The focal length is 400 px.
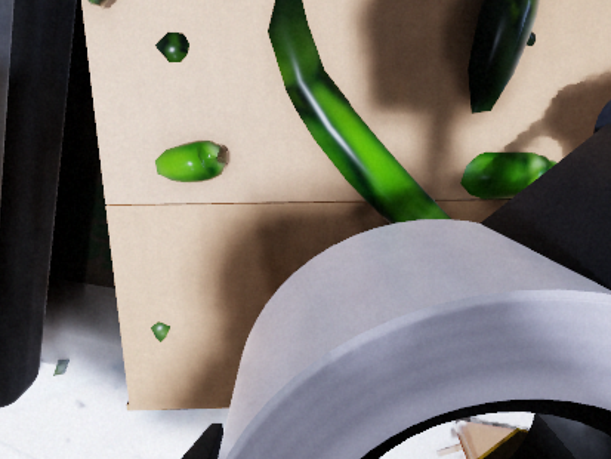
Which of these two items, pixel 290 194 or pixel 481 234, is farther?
pixel 290 194

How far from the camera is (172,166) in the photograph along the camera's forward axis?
0.136m

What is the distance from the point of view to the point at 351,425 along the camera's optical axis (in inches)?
2.54

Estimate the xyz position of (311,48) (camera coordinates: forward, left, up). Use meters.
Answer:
(0.135, -0.002, 0.062)

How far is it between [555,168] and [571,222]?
2.6cm

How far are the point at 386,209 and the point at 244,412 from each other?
0.095 metres

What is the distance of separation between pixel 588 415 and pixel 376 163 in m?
0.092

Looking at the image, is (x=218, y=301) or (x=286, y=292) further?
(x=218, y=301)

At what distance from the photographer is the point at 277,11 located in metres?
0.131

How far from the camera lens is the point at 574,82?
0.146 meters

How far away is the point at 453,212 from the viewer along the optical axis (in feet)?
0.507

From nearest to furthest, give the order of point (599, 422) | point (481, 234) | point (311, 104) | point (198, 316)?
1. point (599, 422)
2. point (481, 234)
3. point (311, 104)
4. point (198, 316)

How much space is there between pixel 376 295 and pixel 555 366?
0.028 metres

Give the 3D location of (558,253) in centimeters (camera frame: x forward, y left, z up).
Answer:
(7.8, -4.8, -0.5)

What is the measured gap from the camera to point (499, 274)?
0.067 metres

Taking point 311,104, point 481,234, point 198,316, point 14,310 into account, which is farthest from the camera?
point 14,310

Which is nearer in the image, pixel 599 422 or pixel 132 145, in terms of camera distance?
pixel 599 422

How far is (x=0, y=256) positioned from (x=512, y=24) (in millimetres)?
415

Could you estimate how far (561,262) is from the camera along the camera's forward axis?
0.247 feet

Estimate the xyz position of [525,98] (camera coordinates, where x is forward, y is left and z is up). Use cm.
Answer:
(14.6, -7.9, 4.7)

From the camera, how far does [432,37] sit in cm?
13.9

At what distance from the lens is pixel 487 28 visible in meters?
0.135
